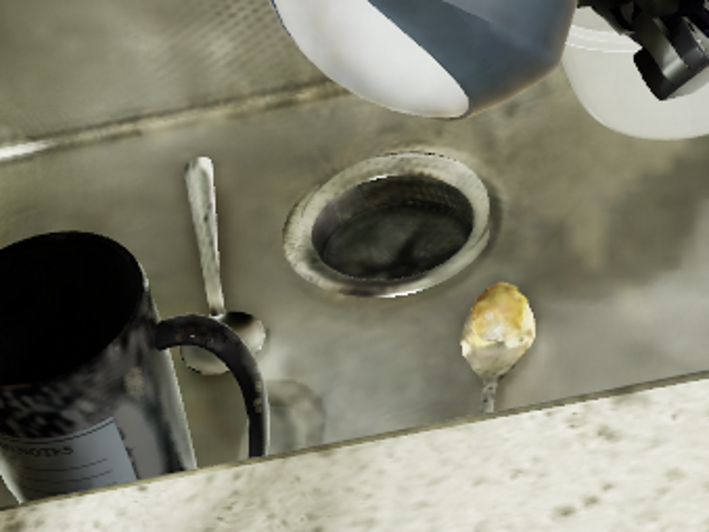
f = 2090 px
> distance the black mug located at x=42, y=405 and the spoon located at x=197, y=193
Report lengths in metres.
0.314 metres.
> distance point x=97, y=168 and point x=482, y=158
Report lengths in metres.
0.216 metres.
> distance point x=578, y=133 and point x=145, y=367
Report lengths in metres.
0.345 metres.
